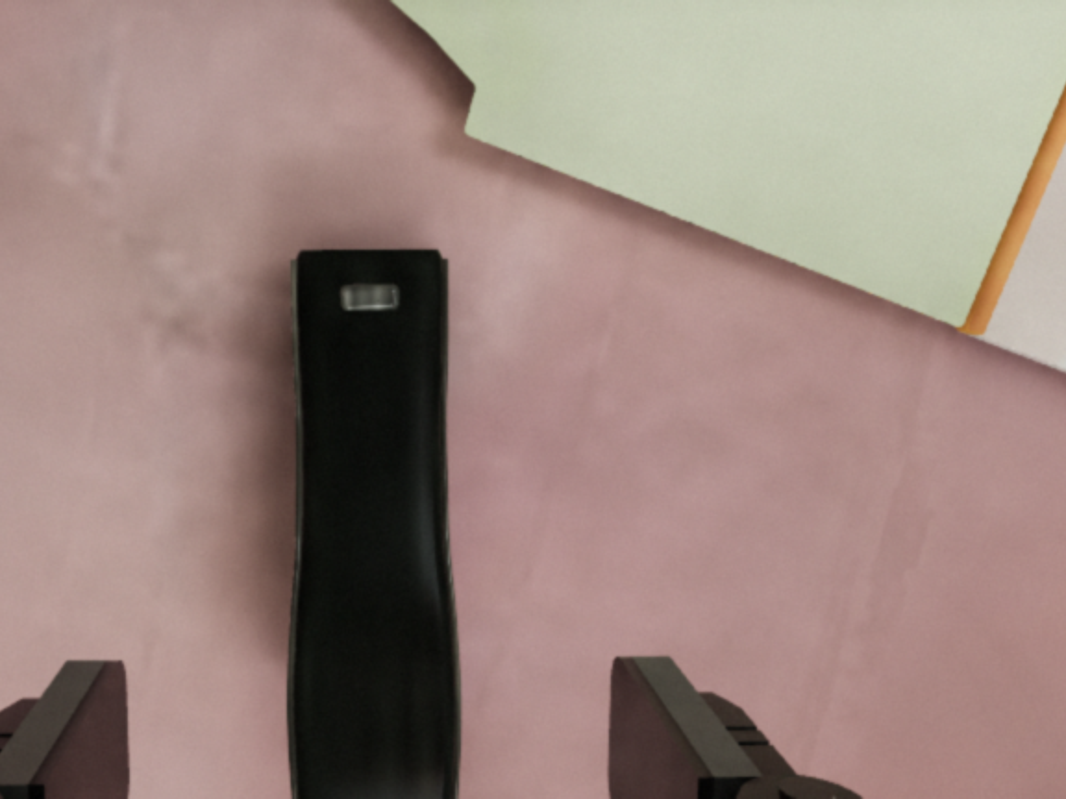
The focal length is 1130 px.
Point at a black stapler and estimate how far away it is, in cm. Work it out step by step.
Location: (365, 722)
Edges: (296, 524), (449, 524)
Span in the image = 449 - 296 = 153 px
True span ~ 2.7 cm
Distance = focal length * true span / span in the image = 1130 * 2.7 / 153 = 19.9 cm
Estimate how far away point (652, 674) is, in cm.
14.0
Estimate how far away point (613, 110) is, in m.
0.228
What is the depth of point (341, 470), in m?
0.203
